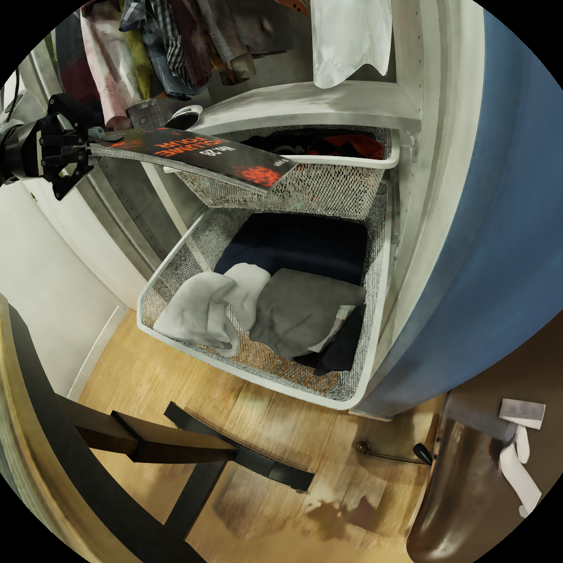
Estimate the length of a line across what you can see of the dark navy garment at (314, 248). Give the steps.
Actual span ~ 34.2 cm
Endpoints: (229, 241), (365, 253)
Span in pixels = sqrt((365 - 229)**2 + (253 - 241)**2) = 137 px
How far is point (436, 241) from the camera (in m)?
0.20
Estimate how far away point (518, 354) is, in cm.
26.8
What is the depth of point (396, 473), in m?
0.57
